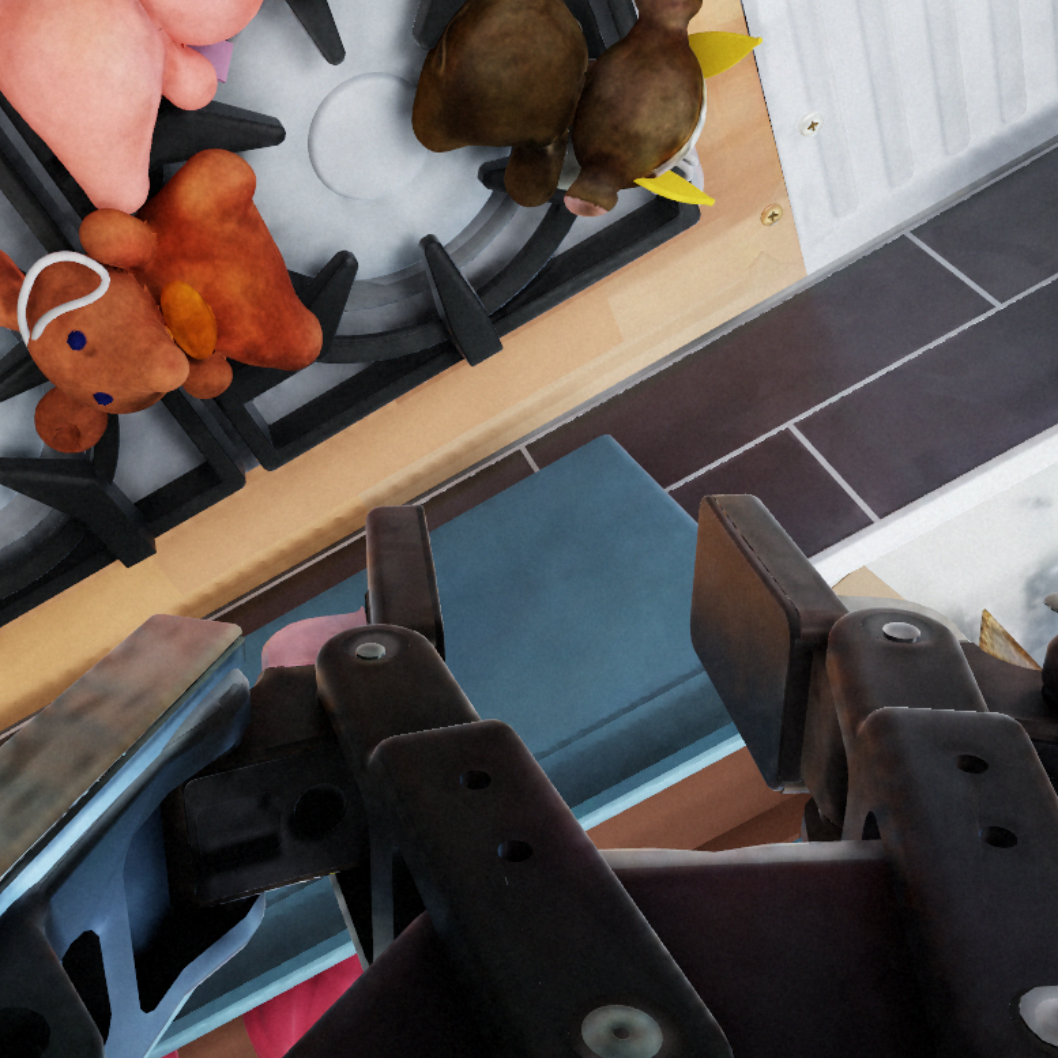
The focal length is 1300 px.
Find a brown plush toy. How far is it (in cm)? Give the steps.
Position in the image: (650, 98)
Endpoints: (423, 62), (705, 111)
Span in the image = √((705 − 423)² + (111 − 62)²) = 286 px
Actual span ≈ 6.2 cm
Distance = focal length × actual span ÷ span in the image = 1300 × 6.2 ÷ 286 = 28.2 cm
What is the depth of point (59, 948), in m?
0.097
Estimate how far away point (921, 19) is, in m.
0.359
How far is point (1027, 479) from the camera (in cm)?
140.2
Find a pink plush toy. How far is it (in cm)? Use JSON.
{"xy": [158, 2], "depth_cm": 25.0}
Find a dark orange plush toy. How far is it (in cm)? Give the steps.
Position in the image: (225, 292)
Endpoints: (88, 213), (158, 400)
Span in the image = √((158 − 88)² + (400 − 213)²) = 200 px
Actual span ≈ 4.2 cm
Distance = focal length × actual span ÷ span in the image = 1300 × 4.2 ÷ 200 = 27.3 cm
